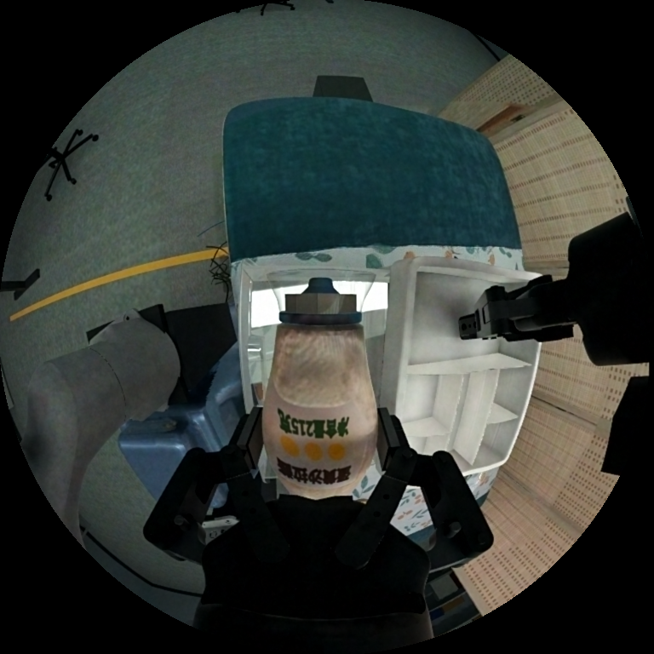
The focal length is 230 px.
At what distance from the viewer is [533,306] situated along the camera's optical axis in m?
0.082

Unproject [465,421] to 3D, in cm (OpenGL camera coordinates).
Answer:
(15.3, -10.5, -20.3)

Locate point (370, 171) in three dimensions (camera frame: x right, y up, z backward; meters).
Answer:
(0.079, 0.284, -0.342)

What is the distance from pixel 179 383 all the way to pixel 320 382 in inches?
12.81

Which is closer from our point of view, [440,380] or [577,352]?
[440,380]

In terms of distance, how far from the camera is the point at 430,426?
0.605ft

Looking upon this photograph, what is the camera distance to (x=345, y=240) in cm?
35.2

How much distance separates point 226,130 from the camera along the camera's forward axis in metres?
0.278

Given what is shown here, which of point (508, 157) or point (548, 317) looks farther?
point (508, 157)

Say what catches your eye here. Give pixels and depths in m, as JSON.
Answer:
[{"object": "cream mayonnaise bottle", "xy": [329, 410], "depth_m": 0.109}, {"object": "white organizer tray", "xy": [438, 438], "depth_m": 0.185}]

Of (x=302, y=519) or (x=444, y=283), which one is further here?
(x=444, y=283)

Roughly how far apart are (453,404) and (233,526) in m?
0.185

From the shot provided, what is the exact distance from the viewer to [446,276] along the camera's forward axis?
0.183 metres

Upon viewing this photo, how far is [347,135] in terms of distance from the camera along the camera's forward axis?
0.322 m

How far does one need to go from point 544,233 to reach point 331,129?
741 millimetres

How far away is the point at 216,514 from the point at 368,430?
57.0 cm

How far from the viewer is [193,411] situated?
0.390m

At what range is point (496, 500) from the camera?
2.042ft
